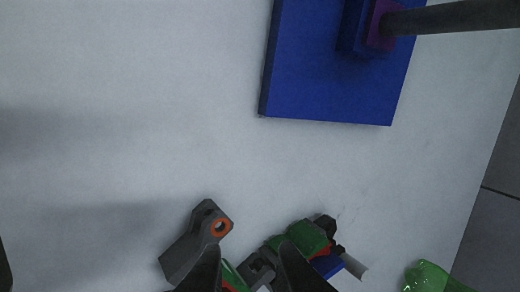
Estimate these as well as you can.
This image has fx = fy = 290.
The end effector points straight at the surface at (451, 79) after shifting 0.235 m right and 0.074 m up.
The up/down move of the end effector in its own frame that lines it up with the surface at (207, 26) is 0.105 m up.
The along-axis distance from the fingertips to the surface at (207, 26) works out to 0.097 m.
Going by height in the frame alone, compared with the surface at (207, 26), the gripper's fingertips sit lower.
